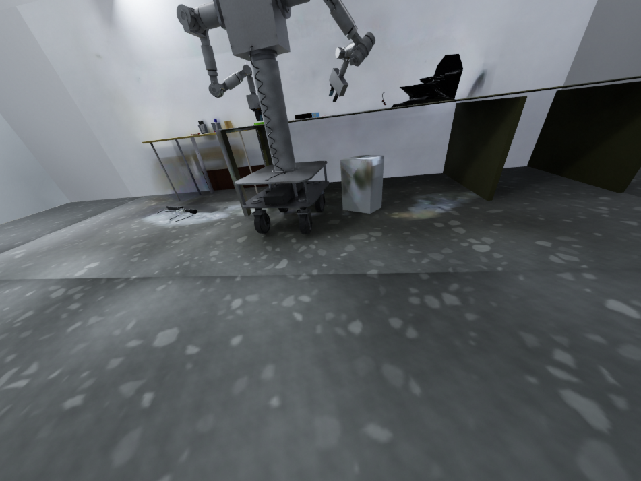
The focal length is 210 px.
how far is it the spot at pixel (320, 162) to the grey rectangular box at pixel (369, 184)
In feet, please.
1.4

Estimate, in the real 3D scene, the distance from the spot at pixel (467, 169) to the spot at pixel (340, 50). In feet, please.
5.0

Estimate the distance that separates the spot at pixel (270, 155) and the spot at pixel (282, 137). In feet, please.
4.5

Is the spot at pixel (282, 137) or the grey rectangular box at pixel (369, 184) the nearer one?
spot at pixel (282, 137)

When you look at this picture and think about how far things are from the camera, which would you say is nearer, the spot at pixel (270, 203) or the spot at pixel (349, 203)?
spot at pixel (270, 203)

